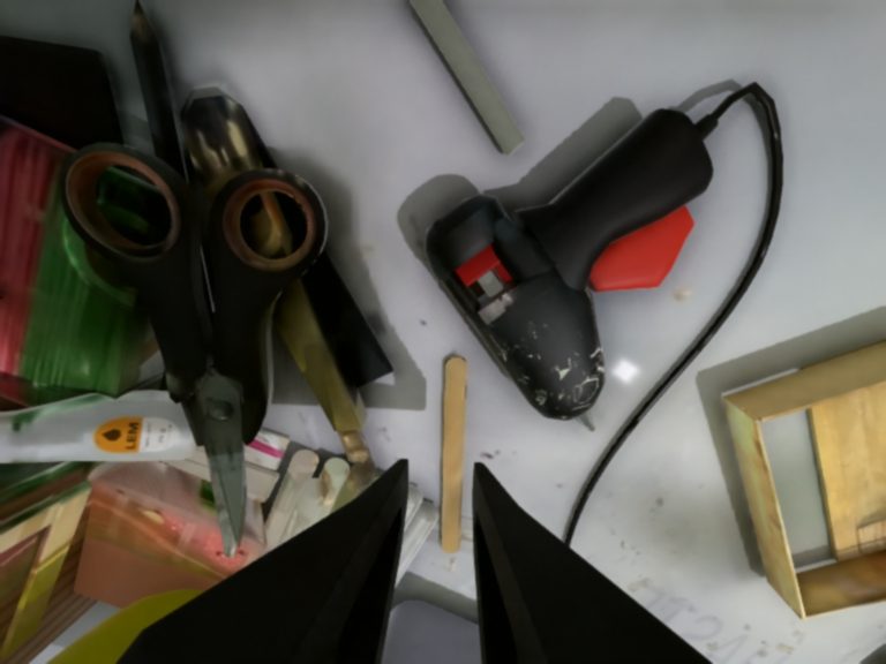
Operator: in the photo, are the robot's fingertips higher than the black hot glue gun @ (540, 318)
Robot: No.
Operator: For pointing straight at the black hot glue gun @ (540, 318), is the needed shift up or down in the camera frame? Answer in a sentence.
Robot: In image space, the end effector points at the black hot glue gun @ (540, 318) after moving up.
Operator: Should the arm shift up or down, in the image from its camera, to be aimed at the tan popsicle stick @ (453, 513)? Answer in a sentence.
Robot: To point right at the tan popsicle stick @ (453, 513), the image-frame shift for the gripper is down.
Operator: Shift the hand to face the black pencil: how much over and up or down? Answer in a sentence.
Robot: To aim the arm at the black pencil, jog it 0.09 meters left and 0.12 meters up.
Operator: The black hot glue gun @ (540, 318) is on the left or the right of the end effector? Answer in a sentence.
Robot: With respect to the fingers, the black hot glue gun @ (540, 318) is located on the right.
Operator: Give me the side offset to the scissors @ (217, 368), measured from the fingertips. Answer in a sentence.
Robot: The lateral move that lines the hand up with the scissors is 0.07 meters left.
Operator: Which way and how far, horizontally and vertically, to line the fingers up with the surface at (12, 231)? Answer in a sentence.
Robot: Aligning the claw with the surface at (12, 231) in the end effector's frame takes 0.13 meters left and 0.08 meters up.
